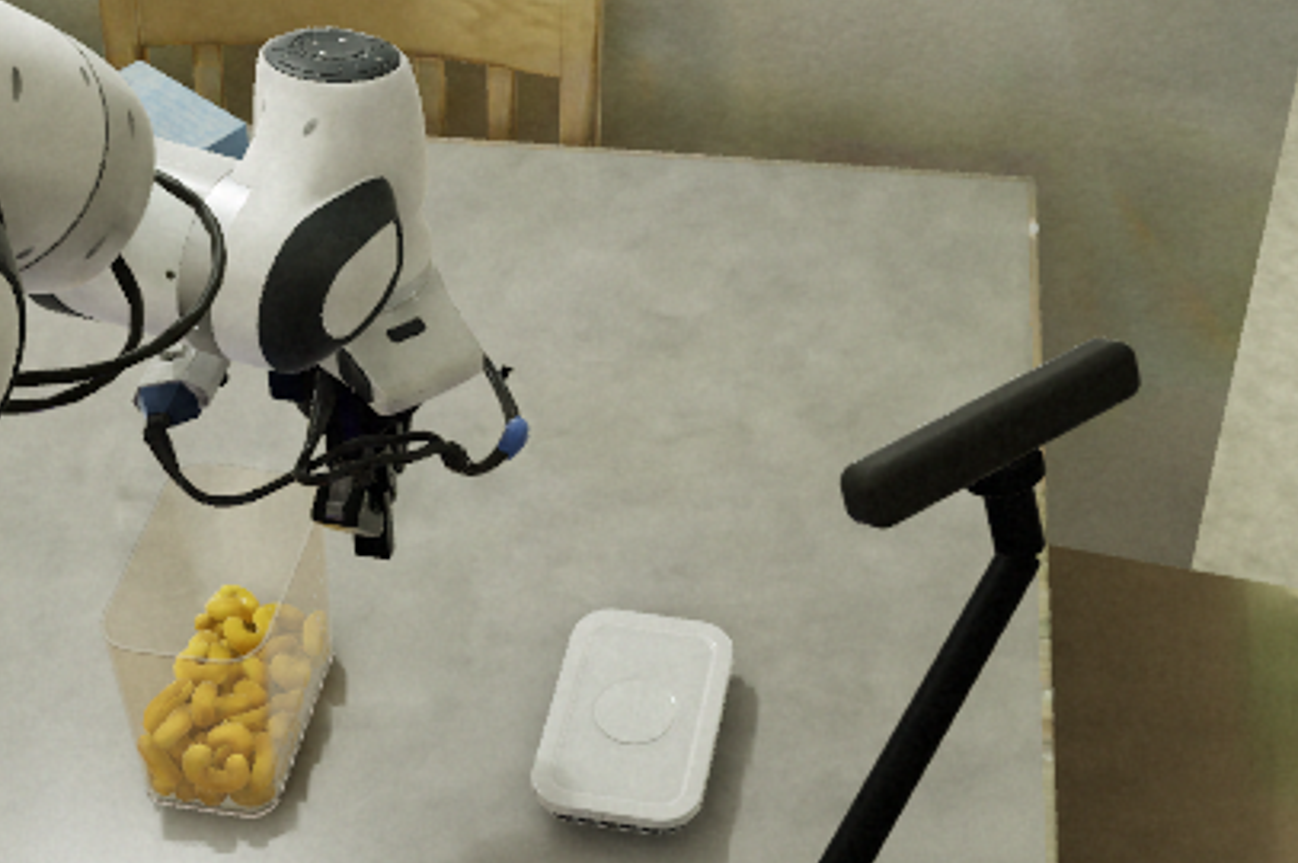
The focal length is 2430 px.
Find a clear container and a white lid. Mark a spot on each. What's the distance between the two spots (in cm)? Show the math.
Clear container: pixel (241, 717), depth ≈ 142.8 cm
White lid: pixel (644, 771), depth ≈ 149.4 cm
Difference across the image ≈ 23.8 cm
Depth difference = 149.4 − 142.8 = 6.6 cm
Distance = √(difference across the image² + depth difference²) = √(23.8² + 6.6²) = 24.7 cm
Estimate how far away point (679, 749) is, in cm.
150.8
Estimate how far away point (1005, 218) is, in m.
1.960
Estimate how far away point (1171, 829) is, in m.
1.885
